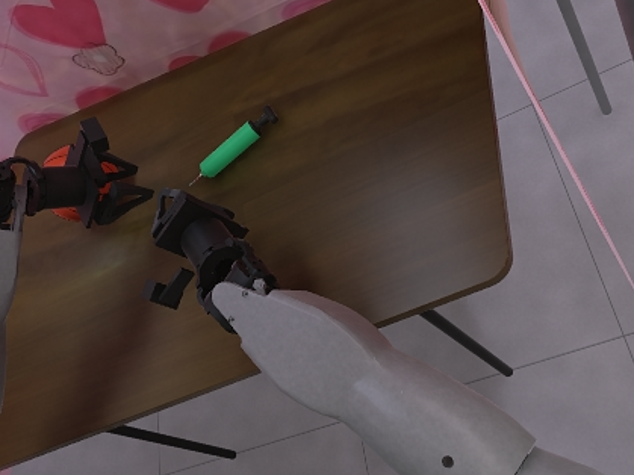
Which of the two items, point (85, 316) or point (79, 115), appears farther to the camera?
point (79, 115)

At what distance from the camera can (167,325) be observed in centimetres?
103.8

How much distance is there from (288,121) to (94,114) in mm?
474

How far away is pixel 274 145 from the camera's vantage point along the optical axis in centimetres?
106.1

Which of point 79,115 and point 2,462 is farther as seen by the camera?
point 79,115

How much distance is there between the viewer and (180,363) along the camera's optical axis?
0.997 m

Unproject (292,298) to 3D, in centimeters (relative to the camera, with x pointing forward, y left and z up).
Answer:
(69.5, 2.4, -6.0)

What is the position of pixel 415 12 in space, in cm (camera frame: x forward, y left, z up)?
(101.4, -14.0, 32.0)

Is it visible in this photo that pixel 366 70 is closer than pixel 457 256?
No

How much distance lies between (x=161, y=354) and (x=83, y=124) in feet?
1.124

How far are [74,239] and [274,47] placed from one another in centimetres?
47.7

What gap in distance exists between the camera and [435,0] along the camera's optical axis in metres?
1.004

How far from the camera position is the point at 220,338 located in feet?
3.207

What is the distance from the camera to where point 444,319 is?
1.203 m

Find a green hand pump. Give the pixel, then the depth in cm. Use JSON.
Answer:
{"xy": [253, 133], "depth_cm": 106.4}

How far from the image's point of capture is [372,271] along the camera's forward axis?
0.890m

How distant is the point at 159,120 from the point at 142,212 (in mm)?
177

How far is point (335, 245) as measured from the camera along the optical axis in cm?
93.5
